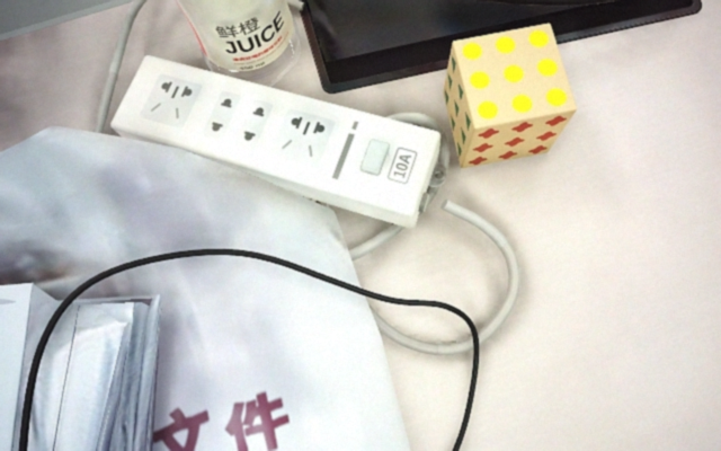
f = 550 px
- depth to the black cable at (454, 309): 30.0 cm
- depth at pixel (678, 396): 30.6 cm
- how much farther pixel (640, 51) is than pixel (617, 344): 5.3 cm
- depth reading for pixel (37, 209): 28.0 cm
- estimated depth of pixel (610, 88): 36.2 cm
